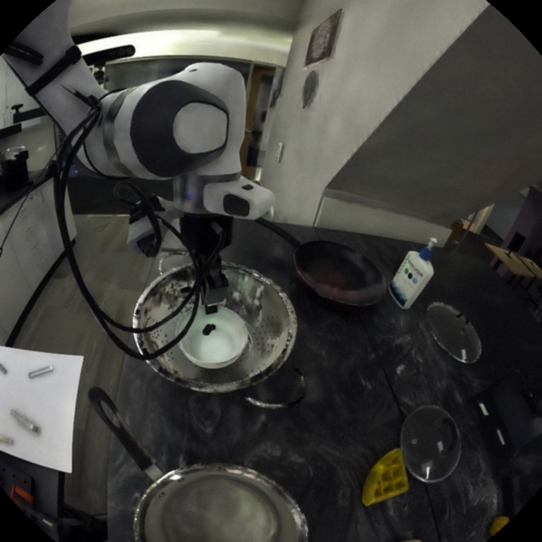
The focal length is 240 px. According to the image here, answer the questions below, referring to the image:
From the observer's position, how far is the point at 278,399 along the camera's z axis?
0.358m

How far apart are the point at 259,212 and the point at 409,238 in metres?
0.990

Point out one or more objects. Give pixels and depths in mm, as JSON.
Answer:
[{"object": "round glass lid", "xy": [461, 334], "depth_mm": 500}, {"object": "toy waffle", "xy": [392, 480], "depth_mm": 223}, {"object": "steel pot", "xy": [231, 505], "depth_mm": 206}, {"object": "white pump bottle", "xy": [418, 276], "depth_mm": 534}, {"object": "frying pan", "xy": [345, 276], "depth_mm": 659}]

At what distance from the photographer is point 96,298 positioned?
161.5cm

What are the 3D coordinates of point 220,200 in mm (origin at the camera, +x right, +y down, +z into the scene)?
(-56, -78, 254)

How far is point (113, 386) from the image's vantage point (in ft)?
3.757

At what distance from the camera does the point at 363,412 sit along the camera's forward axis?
353 millimetres

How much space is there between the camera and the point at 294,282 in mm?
602

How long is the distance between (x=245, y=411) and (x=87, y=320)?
1780mm

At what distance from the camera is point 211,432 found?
0.293 metres

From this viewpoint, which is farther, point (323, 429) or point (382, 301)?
point (382, 301)

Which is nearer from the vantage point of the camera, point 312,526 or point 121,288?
point 312,526

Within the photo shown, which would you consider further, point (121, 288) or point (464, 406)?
point (121, 288)

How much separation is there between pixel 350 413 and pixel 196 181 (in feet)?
1.400

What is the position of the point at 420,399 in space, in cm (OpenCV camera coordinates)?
(31.3, 26.9, 37.8)

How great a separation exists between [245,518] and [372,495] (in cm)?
18.0

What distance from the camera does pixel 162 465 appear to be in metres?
0.232

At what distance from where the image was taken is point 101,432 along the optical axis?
2.943 ft
